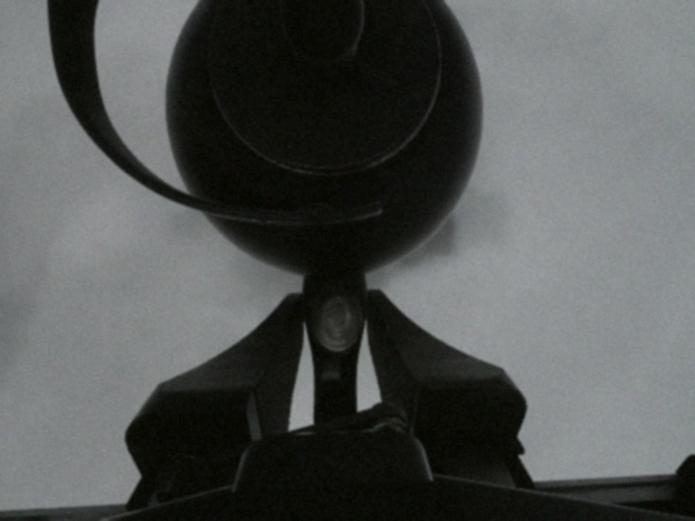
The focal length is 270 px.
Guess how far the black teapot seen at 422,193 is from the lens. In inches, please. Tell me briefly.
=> Somewhere near 3.7 inches.
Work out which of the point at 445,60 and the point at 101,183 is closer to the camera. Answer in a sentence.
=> It's the point at 445,60.
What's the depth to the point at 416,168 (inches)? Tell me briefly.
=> About 3.5 inches.
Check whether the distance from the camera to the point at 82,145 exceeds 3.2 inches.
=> Yes.
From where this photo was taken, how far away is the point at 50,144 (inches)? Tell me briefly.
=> Estimated at 6.7 inches.
